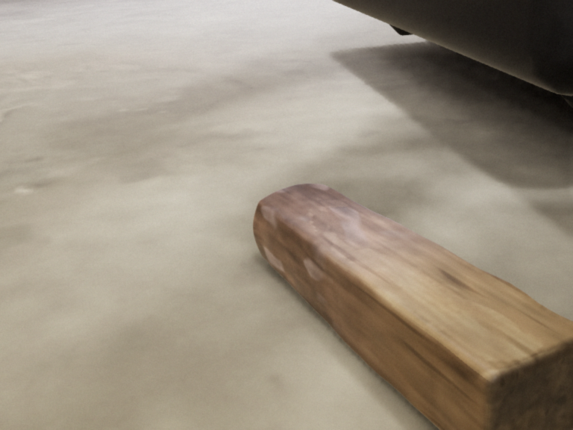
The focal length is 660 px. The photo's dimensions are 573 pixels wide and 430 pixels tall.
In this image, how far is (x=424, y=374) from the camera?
17.9cm

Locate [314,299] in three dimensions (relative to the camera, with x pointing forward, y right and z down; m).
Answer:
(0.235, 0.010, 0.030)

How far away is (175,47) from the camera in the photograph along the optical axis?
827mm

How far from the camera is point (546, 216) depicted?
305 mm

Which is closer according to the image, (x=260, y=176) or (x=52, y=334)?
(x=52, y=334)

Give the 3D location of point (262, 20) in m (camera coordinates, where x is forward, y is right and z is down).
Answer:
(1.011, -0.037, -0.297)

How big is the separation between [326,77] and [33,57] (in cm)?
42.3

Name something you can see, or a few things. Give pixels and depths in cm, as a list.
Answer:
- wooden block [461, 363]: 16.2 cm

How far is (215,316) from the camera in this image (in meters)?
0.245

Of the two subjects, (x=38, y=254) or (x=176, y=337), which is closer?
(x=176, y=337)

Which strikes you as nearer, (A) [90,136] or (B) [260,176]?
(B) [260,176]

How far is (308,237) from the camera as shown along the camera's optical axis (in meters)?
0.231

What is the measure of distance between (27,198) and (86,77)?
34.9 cm

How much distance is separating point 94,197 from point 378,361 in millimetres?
219

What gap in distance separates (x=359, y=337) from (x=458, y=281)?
0.121 feet

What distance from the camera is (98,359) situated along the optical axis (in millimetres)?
225

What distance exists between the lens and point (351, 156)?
40.1 centimetres

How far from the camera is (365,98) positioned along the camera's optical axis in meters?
0.527
